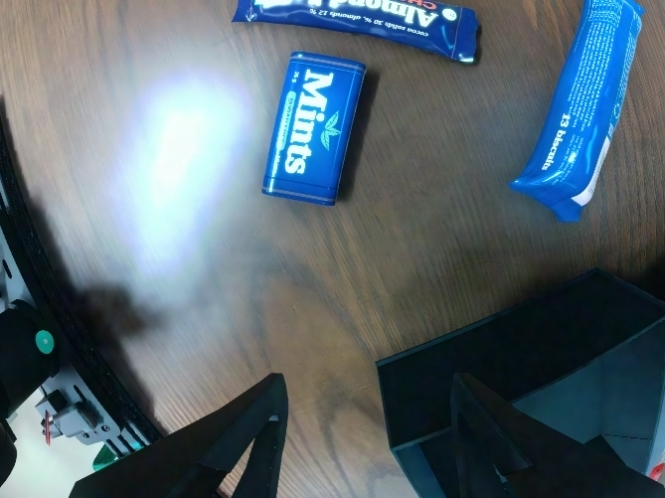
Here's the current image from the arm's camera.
**Find the depth of the blue rectangular container at pixel (324,123). Round it.**
6 inches

**Work out how far left or right the blue rectangular container at pixel (324,123) is from the claw. Round it.**
1 inch left

**If I want the jaws centered on the blue rectangular container at pixel (324,123) vertically in the wrist view, how far up or down do I go? Round it.**
3 inches up

**Along the approach direction, how far must the gripper still advance to reach the blue long snack packet at pixel (581,149)? Round it.**
3 inches

**how far the spot at (315,66) from gripper fingers
Round it.**
6 inches

**How big is the sideways gap from the hand to the blue long snack packet at pixel (581,149), and which way? Round it.**
4 inches right

**how much up/down does the arm need to go, in the end effector's frame, to face the blue long snack packet at pixel (581,149) straight on
Round it.**
3 inches up

